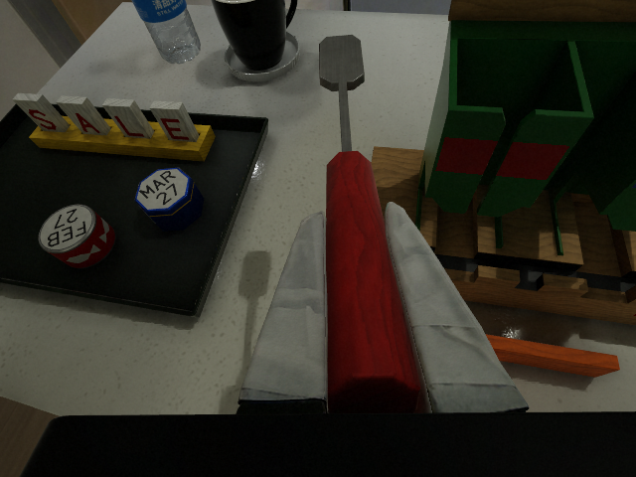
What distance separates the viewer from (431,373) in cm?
6.7

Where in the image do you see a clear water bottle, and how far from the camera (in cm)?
(171, 43), 49.2 cm

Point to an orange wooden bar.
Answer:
(574, 359)

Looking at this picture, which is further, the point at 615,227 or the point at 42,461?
the point at 615,227

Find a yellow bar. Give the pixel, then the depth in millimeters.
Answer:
[97, 142], 422 millimeters

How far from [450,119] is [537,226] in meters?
0.152

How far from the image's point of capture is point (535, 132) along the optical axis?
0.179 metres

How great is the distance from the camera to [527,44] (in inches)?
7.95

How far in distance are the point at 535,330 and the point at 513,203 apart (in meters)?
0.126

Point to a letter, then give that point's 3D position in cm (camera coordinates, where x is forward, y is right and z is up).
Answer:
(80, 106), at (39.4, -26.0, 14.4)

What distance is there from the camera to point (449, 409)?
6.1 cm

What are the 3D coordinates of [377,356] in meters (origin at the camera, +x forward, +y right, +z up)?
(0.067, 0.011, -0.022)

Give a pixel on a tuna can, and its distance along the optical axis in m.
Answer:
[59, 234], 0.335 m

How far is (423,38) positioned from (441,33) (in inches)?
1.06

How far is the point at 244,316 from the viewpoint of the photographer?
32.0cm

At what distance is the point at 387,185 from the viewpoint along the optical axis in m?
0.315

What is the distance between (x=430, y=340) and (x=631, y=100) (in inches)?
8.87

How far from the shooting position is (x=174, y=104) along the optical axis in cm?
37.4

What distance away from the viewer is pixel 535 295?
0.273 metres

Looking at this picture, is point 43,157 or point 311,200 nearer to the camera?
point 311,200

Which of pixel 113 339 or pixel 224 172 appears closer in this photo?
pixel 113 339

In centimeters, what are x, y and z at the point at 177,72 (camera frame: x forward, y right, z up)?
(51.6, -20.2, 23.9)
